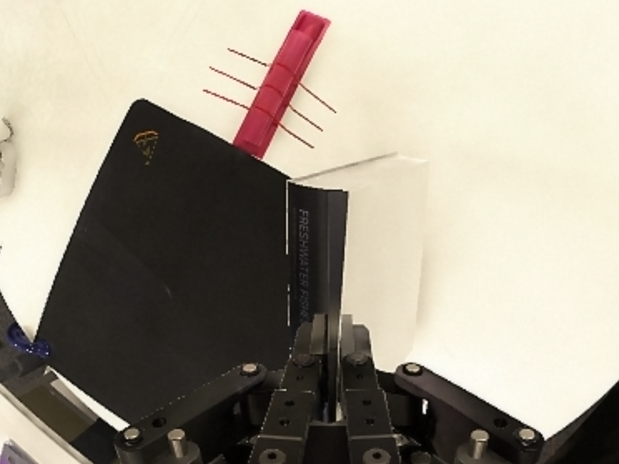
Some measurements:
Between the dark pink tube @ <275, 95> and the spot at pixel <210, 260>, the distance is 22.4 centimetres.
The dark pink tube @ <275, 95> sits 56.1 centimetres from the camera.
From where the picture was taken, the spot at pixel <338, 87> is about 57.8 centimetres away.
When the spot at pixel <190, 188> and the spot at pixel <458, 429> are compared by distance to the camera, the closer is the spot at pixel <458, 429>.
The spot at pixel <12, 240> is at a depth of 65.2 centimetres.
